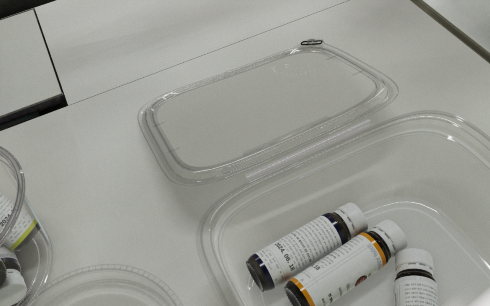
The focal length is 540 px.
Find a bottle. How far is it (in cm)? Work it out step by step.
Position in the image: (348, 275)
Endpoints: (291, 304), (384, 242)
Span in the image = √((384 - 291)² + (304 - 242)²) = 112 px
Physical span ≈ 6.6 cm
Depth = focal length × physical span / span in the image = 540 × 6.6 / 112 = 31.8 cm
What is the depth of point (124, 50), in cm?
50.9
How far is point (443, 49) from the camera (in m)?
0.46
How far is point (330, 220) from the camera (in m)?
0.33
